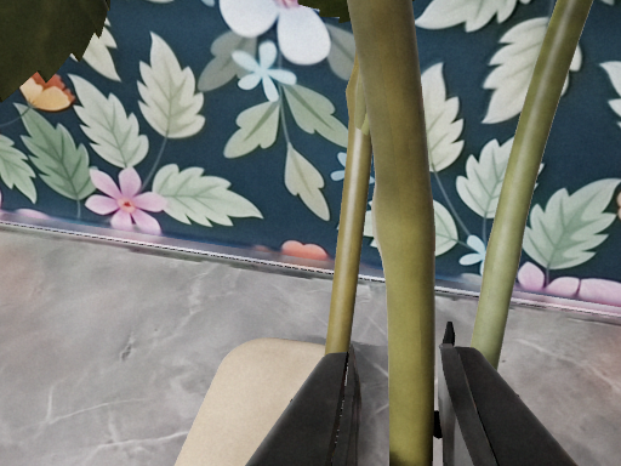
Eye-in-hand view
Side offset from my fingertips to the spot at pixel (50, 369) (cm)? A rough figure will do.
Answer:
left by 19
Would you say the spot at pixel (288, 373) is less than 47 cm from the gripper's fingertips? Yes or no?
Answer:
Yes.
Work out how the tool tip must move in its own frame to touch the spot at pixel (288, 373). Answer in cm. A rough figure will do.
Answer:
left by 4, down by 18 and forward by 21
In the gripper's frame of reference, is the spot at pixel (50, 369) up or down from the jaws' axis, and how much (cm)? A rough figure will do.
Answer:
down by 22
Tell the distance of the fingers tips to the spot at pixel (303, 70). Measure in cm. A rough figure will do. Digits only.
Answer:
37
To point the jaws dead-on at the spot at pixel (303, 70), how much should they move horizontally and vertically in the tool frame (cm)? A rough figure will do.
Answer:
left by 5 and down by 7
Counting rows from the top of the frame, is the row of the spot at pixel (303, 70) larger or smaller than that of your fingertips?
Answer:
Smaller.
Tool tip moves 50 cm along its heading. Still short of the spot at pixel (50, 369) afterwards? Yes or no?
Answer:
No.
